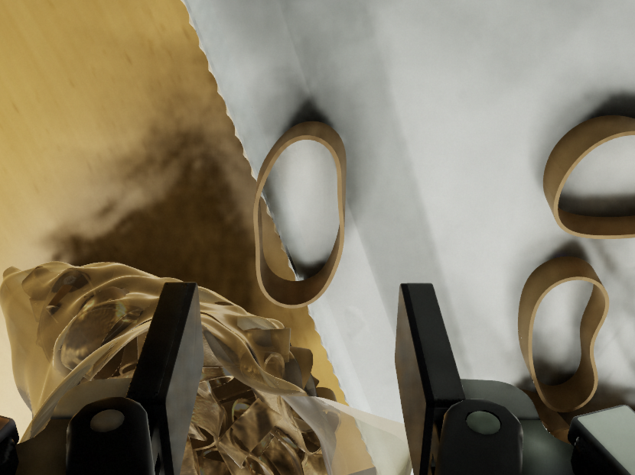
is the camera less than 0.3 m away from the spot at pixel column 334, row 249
yes
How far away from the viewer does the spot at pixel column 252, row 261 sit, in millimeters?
That's 394 mm.
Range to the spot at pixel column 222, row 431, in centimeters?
I'd estimate 26.7 cm.
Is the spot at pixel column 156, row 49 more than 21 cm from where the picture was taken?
yes
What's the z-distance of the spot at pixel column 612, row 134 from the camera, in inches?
Roughly 7.2 in from the viewpoint.
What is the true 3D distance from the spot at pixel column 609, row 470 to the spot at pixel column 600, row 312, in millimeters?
About 125 mm.
